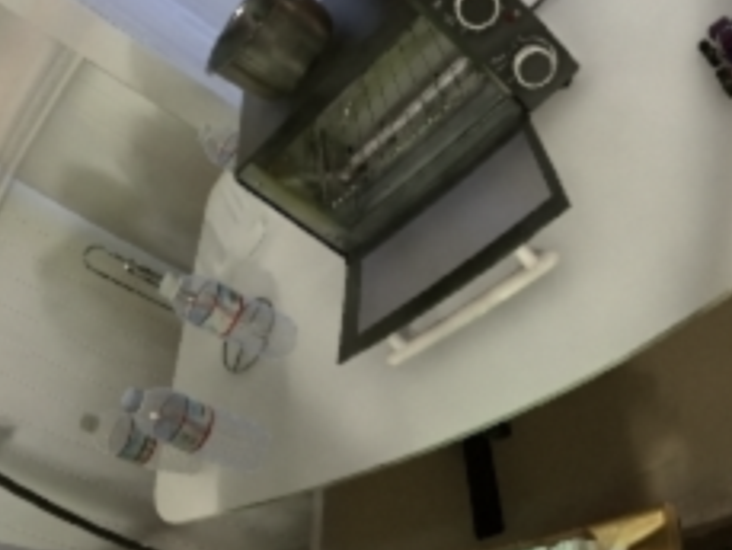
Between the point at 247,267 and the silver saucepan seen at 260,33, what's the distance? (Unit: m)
0.502 metres.
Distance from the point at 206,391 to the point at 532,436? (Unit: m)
0.763 metres.
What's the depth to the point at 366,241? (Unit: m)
0.700 metres.
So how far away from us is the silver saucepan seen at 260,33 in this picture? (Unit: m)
0.534 metres.
